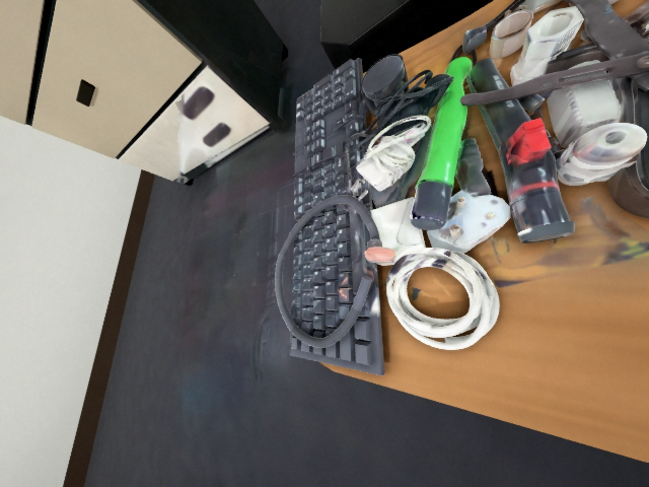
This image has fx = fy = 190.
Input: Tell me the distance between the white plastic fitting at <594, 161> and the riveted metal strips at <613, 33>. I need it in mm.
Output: Approximately 113mm.
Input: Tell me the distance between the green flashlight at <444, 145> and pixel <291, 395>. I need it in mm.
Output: Approximately 672mm.
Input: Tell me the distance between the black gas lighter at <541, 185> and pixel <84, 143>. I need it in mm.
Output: Approximately 1541mm.
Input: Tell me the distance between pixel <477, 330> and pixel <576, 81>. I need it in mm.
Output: Approximately 208mm.
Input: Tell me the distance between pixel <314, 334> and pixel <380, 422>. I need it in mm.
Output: Approximately 347mm.
